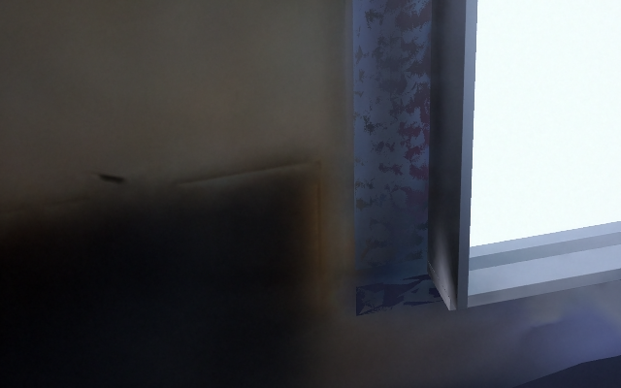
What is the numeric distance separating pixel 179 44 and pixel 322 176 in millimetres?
385

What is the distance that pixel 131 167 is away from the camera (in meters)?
3.005

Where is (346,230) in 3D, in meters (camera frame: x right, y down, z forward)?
(0.066, 0.066, 3.193)

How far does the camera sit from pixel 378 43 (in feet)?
9.861

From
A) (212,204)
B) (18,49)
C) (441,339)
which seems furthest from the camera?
(441,339)

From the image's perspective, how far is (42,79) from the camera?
2.873 metres

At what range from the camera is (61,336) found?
123.98 inches

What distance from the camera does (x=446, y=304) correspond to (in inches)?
125.75

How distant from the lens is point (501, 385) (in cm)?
349.1

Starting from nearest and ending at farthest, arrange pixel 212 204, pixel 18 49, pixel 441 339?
pixel 18 49 → pixel 212 204 → pixel 441 339

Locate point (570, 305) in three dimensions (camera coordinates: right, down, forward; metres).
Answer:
(0.505, 0.216, 3.428)

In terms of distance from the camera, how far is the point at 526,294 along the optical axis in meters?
3.212

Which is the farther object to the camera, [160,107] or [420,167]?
[420,167]

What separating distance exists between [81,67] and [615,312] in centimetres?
122.1

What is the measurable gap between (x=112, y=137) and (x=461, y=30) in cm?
61.2

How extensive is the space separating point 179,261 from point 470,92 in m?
0.617

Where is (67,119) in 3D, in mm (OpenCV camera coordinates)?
(-404, -123, 2924)

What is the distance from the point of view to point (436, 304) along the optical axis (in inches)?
131.43

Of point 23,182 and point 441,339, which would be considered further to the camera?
point 441,339

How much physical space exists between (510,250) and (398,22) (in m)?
0.516

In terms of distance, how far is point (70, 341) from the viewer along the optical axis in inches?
124.44

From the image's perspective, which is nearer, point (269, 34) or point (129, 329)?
point (269, 34)

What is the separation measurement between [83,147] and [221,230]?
1.016 feet
